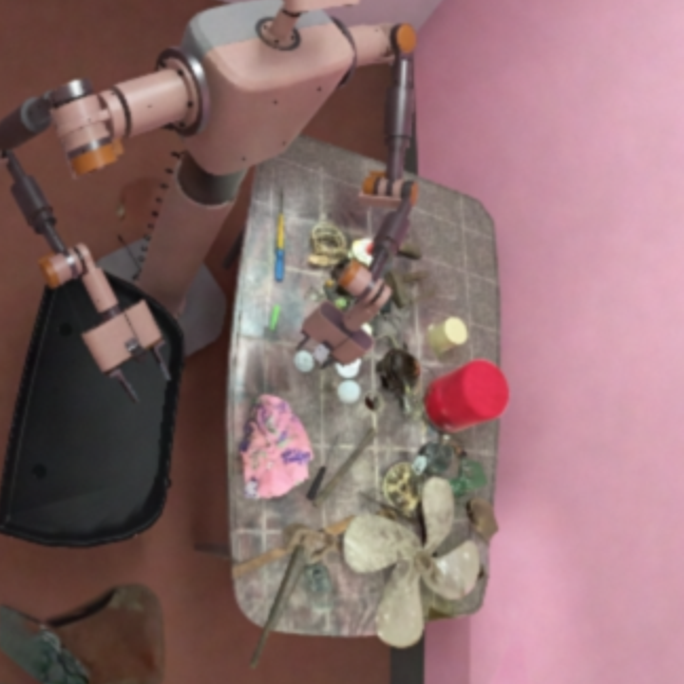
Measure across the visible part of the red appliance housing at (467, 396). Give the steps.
True size ≈ 22.8 cm
Edge pixels: (428, 416), (506, 378)
Apparent size = √((506 − 428)² + (416 − 378)²) = 87 px
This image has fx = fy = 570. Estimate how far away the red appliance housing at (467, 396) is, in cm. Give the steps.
Distance from the camera = focal length × true size ÷ apparent size = 570 × 22.8 ÷ 87 = 149.4 cm
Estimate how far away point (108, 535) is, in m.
1.25
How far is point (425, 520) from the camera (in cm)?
129.3
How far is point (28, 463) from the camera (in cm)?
123.9
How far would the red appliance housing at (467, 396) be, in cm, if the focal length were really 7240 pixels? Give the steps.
Distance from the camera = focal length × true size ÷ apparent size = 7240 × 22.8 ÷ 87 = 1897.4 cm
